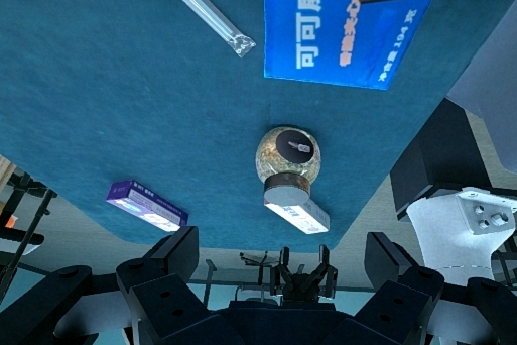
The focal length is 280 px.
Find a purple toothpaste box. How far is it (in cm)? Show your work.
Position in the image: (148, 206)
Edges: (111, 185), (187, 223)
Size in the image = √((187 − 111)² + (223 − 185)²) = 85 px
True size ≈ 19.2 cm
Depth = focal length × true size ÷ size in the image = 280 × 19.2 ÷ 85 = 63.2 cm
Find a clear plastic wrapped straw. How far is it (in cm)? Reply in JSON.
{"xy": [195, 2], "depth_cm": 25.7}
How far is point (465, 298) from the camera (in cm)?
9.6
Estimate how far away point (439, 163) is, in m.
0.587
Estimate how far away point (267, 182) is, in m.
0.382
